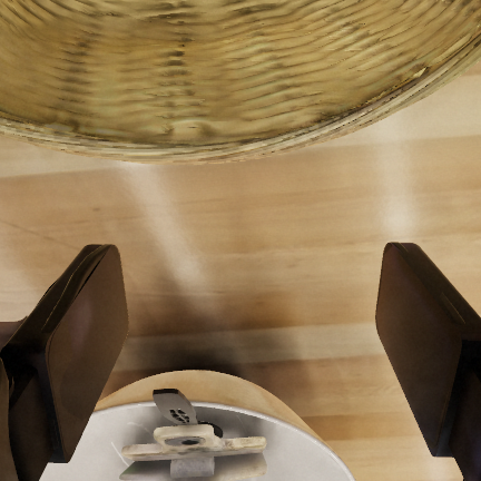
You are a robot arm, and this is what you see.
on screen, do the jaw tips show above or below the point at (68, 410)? Above.
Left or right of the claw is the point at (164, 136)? Left.
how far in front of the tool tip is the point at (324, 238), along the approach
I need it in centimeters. 12.2 cm.
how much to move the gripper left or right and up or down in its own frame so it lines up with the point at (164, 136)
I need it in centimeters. Left 2.9 cm, then up 2.4 cm.
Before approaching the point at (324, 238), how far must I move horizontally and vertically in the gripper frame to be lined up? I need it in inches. Right 1.4 in, then down 1.6 in.
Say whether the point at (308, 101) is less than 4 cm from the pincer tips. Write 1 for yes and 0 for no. 0
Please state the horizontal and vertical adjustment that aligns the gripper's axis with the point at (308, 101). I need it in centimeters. Right 1.8 cm, then up 3.4 cm.
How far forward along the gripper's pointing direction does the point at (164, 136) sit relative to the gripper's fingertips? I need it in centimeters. 5.4 cm.
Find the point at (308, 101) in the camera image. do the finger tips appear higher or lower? Lower.
